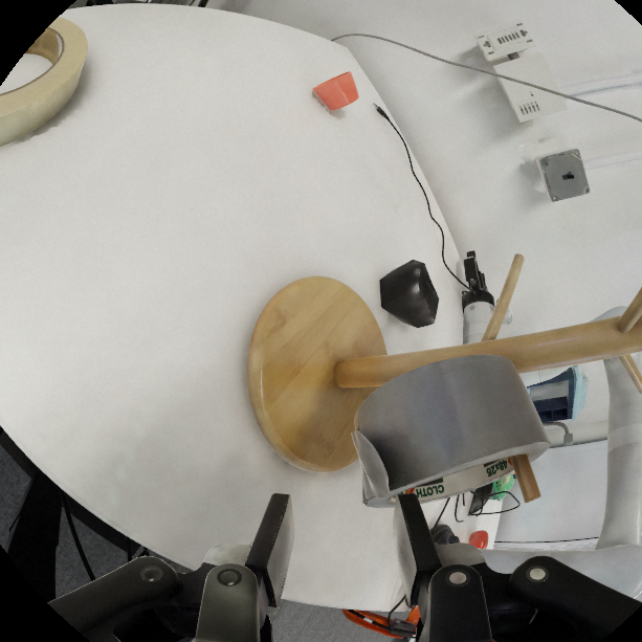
**Question:** what is the distance from camera to the red cup at x=330, y=89 minus the distance to the gray tape at x=467, y=415
(in metres) A rough figure will do.
**Answer:** 0.18

**Question:** Answer this for the image: the wooden holder at x=327, y=342 closer to the camera than pixel x=50, y=335?
**Answer:** no

**Question:** Let me know the depth of pixel x=511, y=268. (in metres) A rough figure will do.
**Answer:** 0.17

**Question:** need distance the red cup at x=330, y=89 to the wooden holder at x=327, y=342
(in metres) A rough figure will do.
**Answer:** 0.31

**Question:** What distance is pixel x=269, y=361 from the camera at? (in metres) A rough figure will do.
**Answer:** 0.18

**Question:** How far back from the lens is pixel x=189, y=98? (in metres) A rough figure will do.
**Answer:** 0.17

**Question:** Report the depth difference of pixel x=360, y=243 with respect to pixel x=496, y=440. (in metres) A rough figure will do.
**Answer:** 0.23

